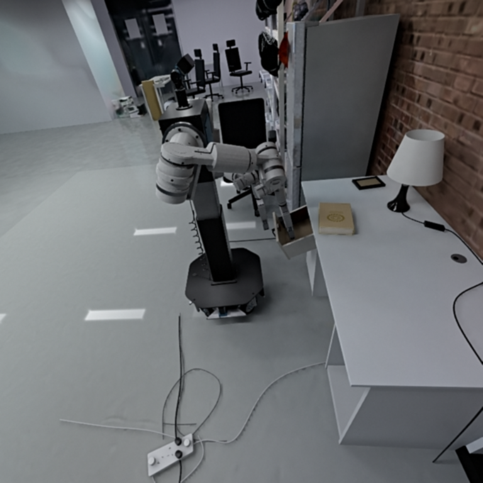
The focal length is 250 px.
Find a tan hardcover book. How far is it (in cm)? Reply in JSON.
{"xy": [331, 222], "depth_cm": 122.7}
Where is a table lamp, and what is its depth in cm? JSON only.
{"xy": [425, 167], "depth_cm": 108.0}
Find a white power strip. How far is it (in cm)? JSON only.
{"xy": [170, 451], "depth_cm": 123.1}
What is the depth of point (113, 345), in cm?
173.0
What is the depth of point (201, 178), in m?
1.138
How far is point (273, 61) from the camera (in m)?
2.054
